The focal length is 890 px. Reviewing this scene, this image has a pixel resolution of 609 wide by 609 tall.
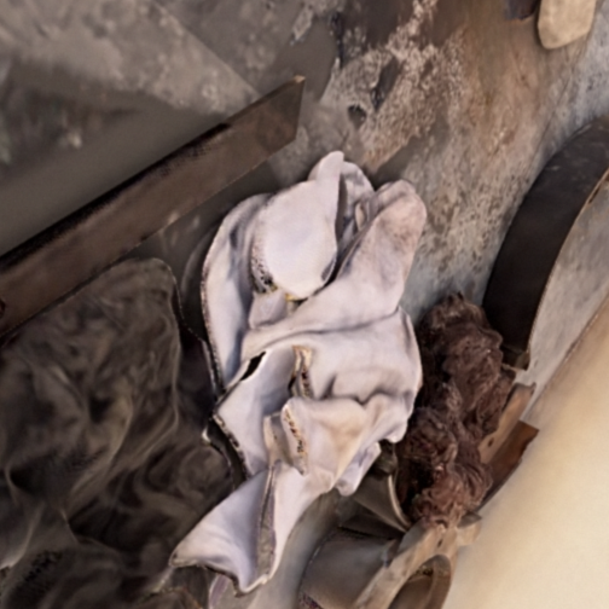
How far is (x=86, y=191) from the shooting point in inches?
11.30

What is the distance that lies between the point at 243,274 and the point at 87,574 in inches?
4.74

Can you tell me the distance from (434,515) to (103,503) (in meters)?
0.203

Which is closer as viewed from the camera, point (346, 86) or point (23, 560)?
point (23, 560)

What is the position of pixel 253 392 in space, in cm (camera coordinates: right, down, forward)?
(-1.9, 3.3, 33.7)

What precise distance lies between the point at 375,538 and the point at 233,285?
20.9 cm

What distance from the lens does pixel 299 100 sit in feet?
1.109

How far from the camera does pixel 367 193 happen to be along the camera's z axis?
1.279 ft

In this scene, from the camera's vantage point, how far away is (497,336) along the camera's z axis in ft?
1.606

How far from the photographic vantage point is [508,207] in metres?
0.514

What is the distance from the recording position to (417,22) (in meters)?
0.384

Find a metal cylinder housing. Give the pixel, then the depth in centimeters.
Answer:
(371, 586), 46.2 centimeters

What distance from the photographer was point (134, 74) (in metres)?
0.284

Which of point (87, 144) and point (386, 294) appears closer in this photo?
point (87, 144)

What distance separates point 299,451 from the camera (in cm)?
35.0

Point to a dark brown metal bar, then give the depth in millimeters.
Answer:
(244, 138), 324 millimeters

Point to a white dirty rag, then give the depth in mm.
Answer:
[320,279], 348 mm

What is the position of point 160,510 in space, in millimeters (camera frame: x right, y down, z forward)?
(-52, 75, 327)

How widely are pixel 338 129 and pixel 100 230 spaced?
0.403 ft

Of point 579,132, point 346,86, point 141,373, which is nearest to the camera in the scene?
point 141,373
